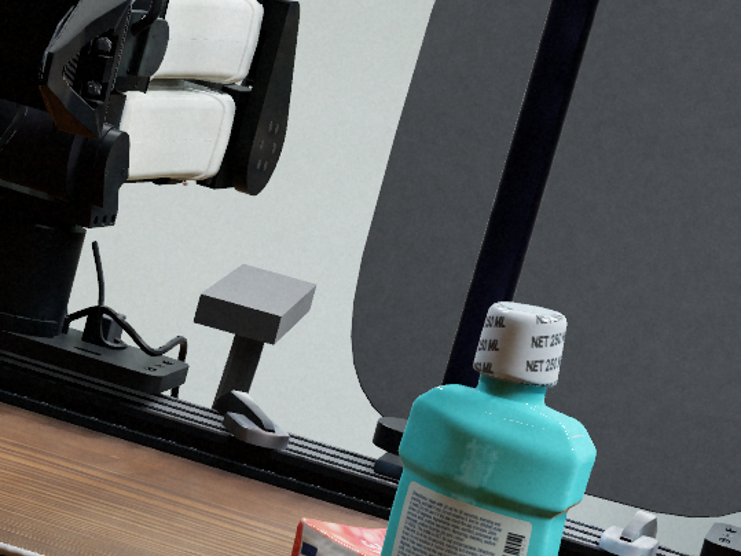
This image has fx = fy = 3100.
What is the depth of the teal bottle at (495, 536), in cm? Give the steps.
Real span ~ 6.8 cm
Edges: (391, 510), (557, 552)
Apparent span = sqrt((557 - 391)**2 + (552 - 510)**2) = 171 px
Distance = focal length * real span / apparent span = 3100 * 6.8 / 171 = 123.3 cm
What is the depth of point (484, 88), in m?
2.92
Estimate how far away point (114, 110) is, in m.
1.66
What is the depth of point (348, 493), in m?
1.64
